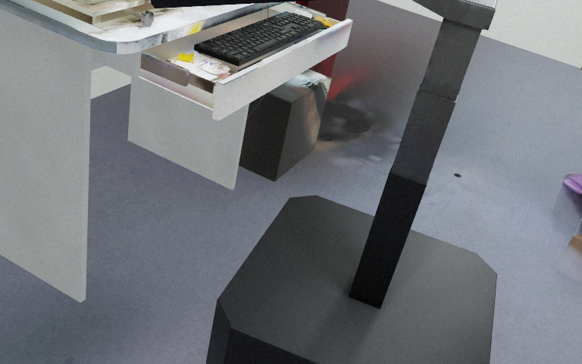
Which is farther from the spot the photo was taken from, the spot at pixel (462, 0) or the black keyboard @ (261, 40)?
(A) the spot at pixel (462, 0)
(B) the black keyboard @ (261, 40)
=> (B)
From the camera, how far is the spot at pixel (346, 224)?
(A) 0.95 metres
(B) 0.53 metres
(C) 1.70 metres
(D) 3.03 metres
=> (C)
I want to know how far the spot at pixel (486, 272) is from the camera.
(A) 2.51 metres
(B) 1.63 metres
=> (B)
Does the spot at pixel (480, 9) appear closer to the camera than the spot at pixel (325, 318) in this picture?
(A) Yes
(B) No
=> (A)
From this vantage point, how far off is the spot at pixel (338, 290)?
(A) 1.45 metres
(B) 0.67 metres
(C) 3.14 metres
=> (A)
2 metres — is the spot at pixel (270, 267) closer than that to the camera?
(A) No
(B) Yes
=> (B)
